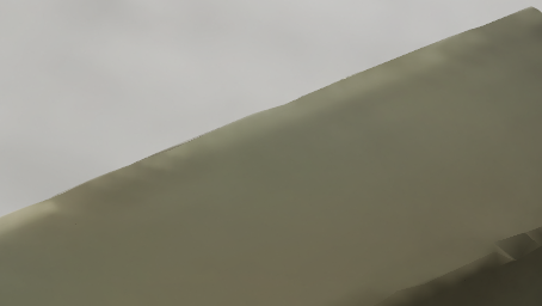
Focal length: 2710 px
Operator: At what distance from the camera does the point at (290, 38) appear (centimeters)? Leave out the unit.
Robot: 56.3
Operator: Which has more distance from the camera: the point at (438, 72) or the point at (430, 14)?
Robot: point at (430, 14)
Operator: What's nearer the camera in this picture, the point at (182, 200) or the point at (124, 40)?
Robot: point at (182, 200)
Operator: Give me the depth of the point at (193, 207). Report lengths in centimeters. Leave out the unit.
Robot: 34.4
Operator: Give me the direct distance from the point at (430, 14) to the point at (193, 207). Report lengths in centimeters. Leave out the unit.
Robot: 24.0
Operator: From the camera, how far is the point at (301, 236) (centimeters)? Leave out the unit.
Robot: 34.3
